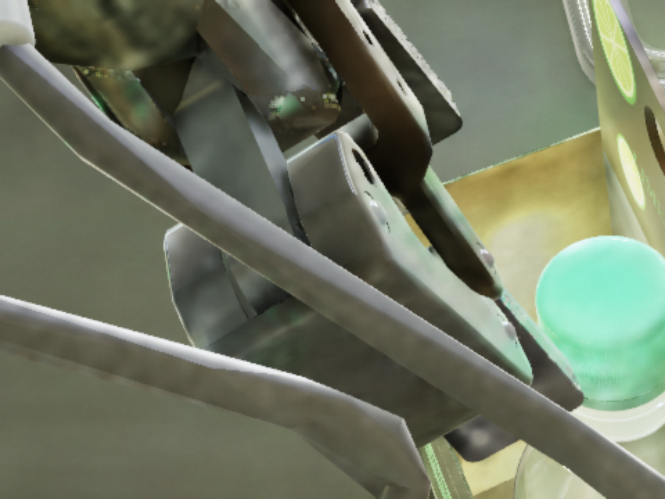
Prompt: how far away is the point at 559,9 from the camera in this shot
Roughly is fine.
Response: 0.74 m

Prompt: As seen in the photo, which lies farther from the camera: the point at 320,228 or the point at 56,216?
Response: the point at 56,216

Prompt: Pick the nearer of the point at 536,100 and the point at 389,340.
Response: the point at 389,340

